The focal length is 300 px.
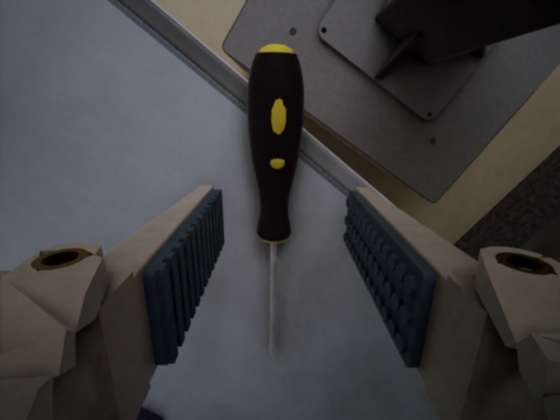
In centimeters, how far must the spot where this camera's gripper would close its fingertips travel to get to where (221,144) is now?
5.9

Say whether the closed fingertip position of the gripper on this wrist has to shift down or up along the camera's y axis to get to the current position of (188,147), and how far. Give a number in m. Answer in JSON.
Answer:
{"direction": "up", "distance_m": 0.032}

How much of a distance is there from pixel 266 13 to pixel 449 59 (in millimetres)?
316

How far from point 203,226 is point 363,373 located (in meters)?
0.163

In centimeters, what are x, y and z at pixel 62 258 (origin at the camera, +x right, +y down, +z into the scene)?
(-2.9, 0.6, 4.0)

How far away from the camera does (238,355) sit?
0.182m

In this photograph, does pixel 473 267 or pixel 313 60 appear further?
pixel 313 60

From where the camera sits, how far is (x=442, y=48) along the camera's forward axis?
0.438m

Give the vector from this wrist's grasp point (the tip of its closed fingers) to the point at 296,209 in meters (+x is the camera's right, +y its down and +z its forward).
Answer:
(0.007, -0.003, 0.050)

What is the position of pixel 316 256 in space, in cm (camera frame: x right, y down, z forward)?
(1.9, 2.4, 16.1)

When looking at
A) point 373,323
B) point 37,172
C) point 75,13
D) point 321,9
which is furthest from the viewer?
point 321,9

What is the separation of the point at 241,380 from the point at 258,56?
180 mm

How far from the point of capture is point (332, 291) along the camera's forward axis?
167 mm

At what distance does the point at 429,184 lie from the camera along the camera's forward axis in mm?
592

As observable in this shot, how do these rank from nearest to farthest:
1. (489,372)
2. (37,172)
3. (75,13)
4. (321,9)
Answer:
(489,372), (75,13), (37,172), (321,9)

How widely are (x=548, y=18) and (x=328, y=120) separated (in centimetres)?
32.1

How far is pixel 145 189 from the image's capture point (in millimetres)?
150

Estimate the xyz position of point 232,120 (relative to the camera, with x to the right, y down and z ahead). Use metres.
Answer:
(-0.022, -0.041, 0.139)

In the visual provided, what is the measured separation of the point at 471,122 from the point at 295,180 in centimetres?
55.0

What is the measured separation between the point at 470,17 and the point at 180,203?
16.10 inches

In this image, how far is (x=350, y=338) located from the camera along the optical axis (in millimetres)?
177

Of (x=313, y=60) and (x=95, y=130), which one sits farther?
(x=313, y=60)

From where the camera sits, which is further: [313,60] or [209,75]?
[313,60]

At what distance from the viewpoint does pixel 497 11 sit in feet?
0.995

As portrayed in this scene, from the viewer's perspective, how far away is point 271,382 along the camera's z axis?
7.42 inches

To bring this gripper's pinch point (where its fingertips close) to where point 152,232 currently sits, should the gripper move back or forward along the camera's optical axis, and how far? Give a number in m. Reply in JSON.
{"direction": "back", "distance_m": 0.041}

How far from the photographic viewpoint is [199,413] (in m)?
0.197
